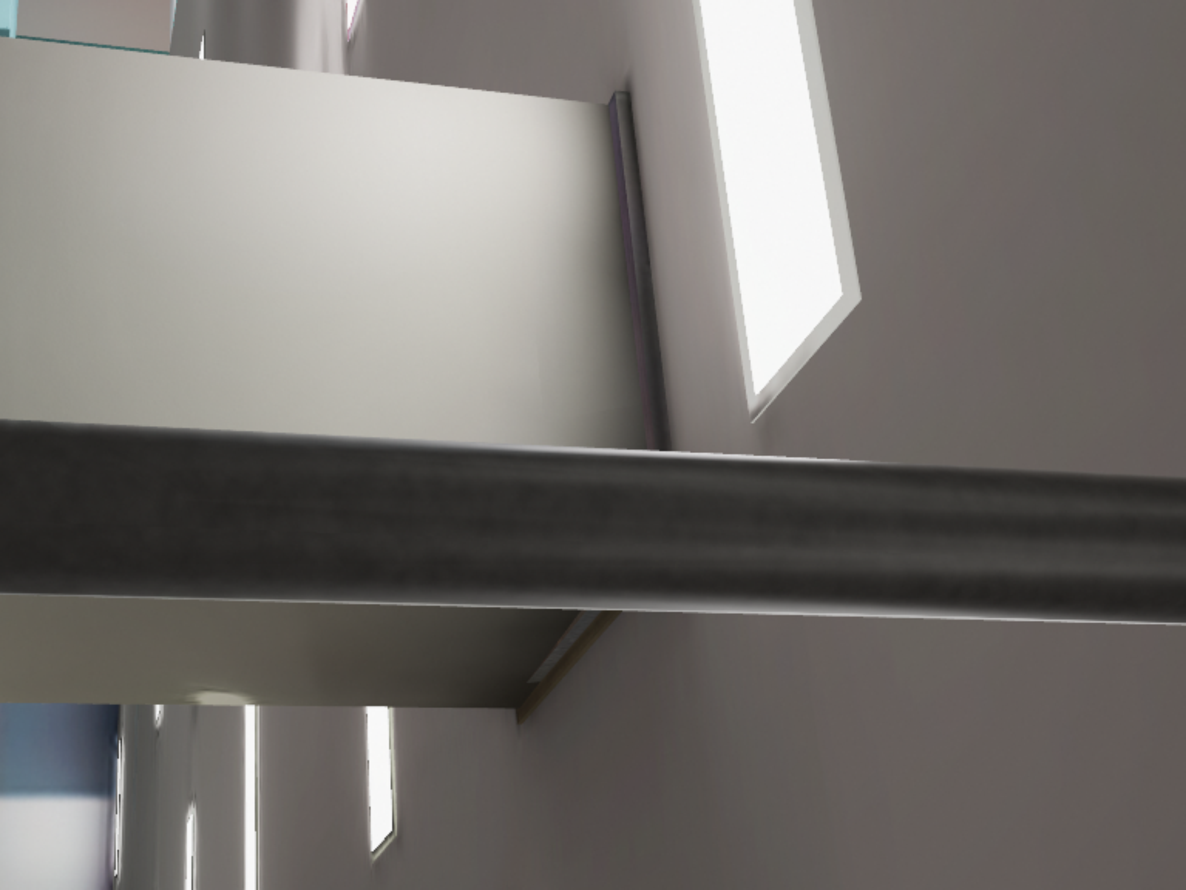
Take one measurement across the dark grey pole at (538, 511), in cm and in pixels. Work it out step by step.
Actual size ≈ 1.8 cm
Endpoints: (536, 608), (541, 445)
Size in the image = sqrt((541 - 536)^2 + (608 - 445)^2) = 163 px
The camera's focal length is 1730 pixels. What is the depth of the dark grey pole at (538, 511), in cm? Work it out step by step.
Depth = focal length * actual size / size in the image = 1730 * 1.8 / 163 = 19.1 cm
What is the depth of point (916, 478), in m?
0.198
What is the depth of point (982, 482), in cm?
20.0
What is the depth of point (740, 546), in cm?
18.9
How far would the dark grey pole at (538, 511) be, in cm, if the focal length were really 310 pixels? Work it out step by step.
Depth = focal length * actual size / size in the image = 310 * 1.8 / 163 = 3.4 cm
